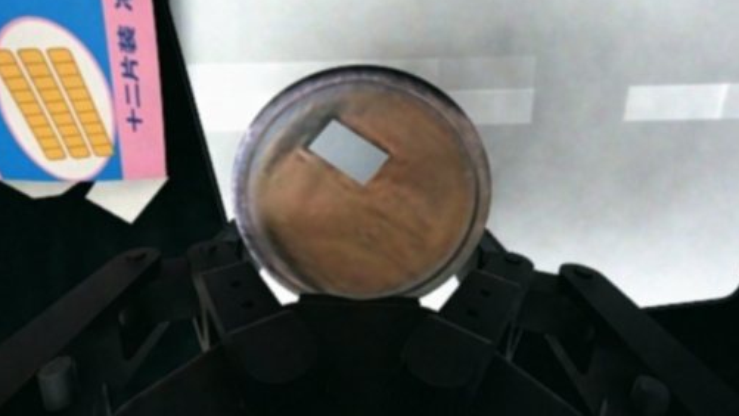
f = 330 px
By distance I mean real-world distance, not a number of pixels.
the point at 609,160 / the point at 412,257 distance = 0.141 metres
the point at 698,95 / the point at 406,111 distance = 0.177 metres
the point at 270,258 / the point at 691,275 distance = 0.248 metres
